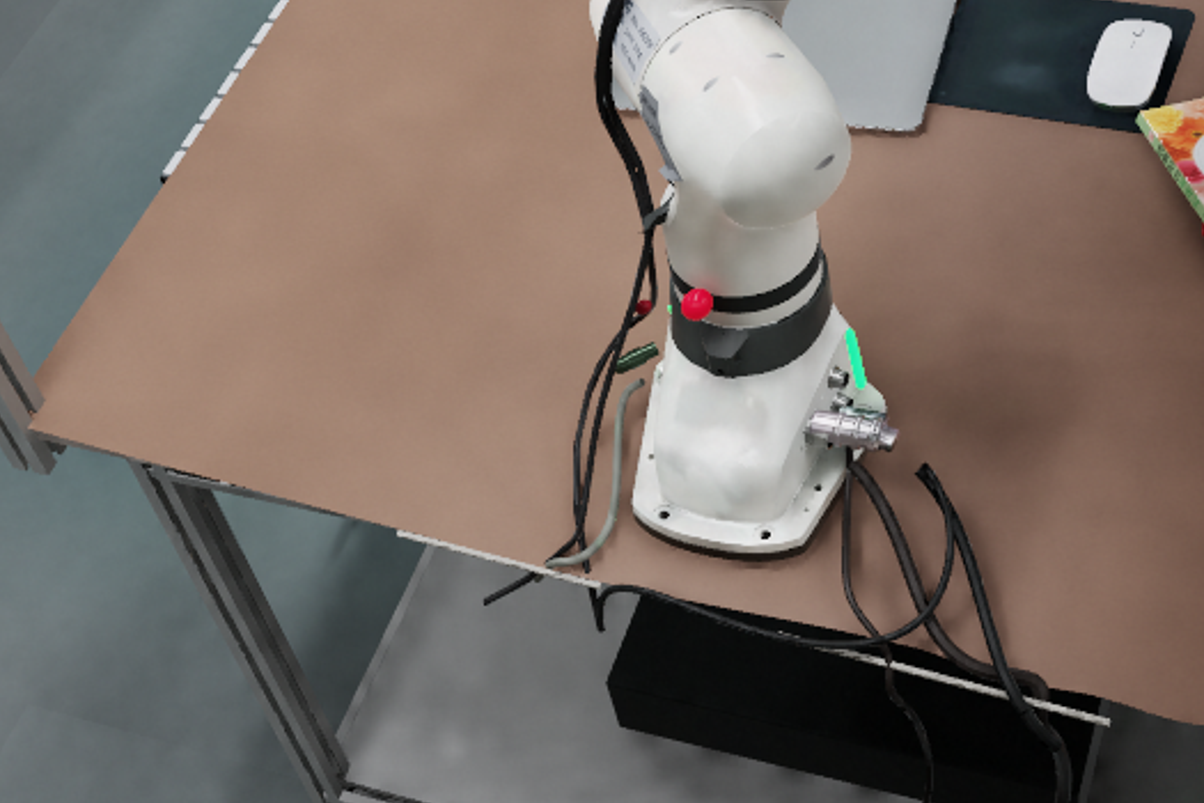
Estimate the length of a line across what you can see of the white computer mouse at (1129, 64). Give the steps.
True span ~ 6.1 cm
Edge pixels: (1093, 53), (1160, 75)
Span in pixels = sqrt((1160 - 1093)**2 + (75 - 53)**2) = 71 px
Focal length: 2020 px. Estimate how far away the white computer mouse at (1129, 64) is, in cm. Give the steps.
Depth = focal length * true span / span in pixels = 2020 * 6.1 / 71 = 173.5 cm
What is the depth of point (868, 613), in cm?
146.7
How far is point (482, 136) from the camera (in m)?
1.905
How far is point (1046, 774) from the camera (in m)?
1.927
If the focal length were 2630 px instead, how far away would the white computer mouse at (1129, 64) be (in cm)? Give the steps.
Depth = focal length * true span / span in pixels = 2630 * 6.1 / 71 = 226.0 cm
